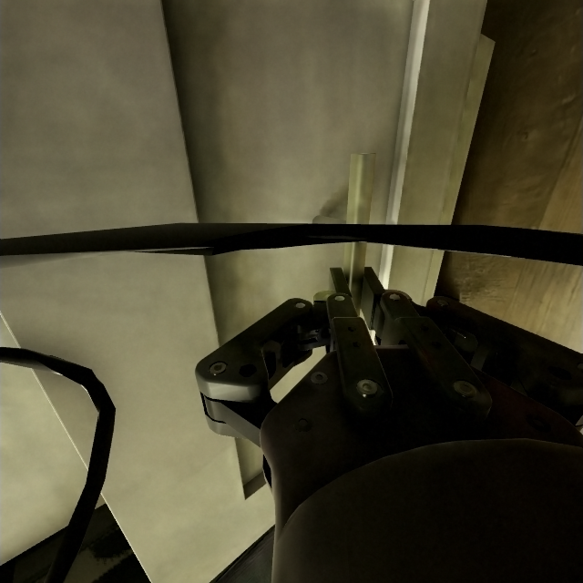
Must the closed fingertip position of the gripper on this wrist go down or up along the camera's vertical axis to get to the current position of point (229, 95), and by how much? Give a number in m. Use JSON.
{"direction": "up", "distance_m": 0.077}

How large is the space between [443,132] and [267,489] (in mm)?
311

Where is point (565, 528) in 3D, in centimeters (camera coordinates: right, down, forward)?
(3.0, 2.6, 3.0)

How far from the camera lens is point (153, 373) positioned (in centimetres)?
12.7

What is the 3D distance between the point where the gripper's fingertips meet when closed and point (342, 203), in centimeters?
5.2

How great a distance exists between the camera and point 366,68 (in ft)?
0.51

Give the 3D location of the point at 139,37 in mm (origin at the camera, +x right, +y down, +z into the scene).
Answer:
(-48, -80, 86)

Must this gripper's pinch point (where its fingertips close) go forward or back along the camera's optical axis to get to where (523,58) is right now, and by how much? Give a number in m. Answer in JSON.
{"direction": "forward", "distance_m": 0.288}

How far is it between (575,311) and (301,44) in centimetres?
64.5

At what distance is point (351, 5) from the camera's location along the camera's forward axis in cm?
13.6

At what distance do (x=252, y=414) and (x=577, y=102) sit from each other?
0.66 metres

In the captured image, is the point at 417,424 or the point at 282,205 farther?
the point at 282,205

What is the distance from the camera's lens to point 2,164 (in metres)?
0.08

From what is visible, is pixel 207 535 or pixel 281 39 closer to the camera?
pixel 281 39

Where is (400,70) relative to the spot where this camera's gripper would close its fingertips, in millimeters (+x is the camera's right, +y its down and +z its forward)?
(32, -132, 0)

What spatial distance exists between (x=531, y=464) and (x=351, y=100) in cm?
17.8

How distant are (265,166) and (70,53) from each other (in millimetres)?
77

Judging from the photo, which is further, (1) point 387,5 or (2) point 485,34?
(2) point 485,34

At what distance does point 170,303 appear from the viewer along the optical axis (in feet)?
0.40

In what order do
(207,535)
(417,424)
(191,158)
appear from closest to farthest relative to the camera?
(417,424), (191,158), (207,535)

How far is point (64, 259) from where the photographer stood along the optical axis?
0.02 meters

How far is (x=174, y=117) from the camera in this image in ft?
0.32

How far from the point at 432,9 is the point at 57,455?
0.41m

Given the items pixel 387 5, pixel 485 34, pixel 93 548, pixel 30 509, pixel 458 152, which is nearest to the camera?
pixel 387 5

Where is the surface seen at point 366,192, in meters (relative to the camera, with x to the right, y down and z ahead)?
(0.036, -0.048, 0.131)

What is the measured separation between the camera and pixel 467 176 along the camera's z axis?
1.862ft

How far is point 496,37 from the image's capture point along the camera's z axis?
476 mm
